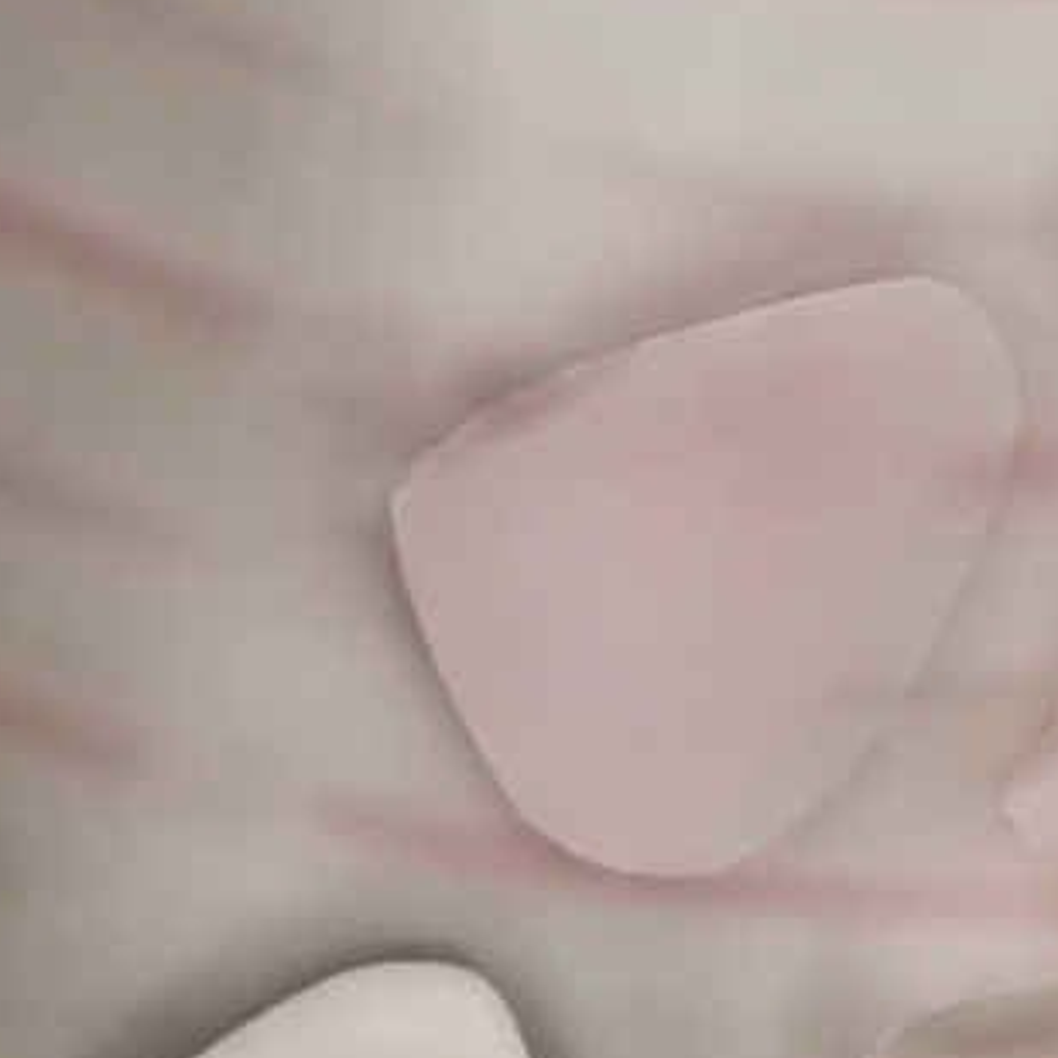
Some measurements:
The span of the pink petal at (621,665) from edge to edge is 0.030 m.
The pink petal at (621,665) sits 0.104 m from the camera.
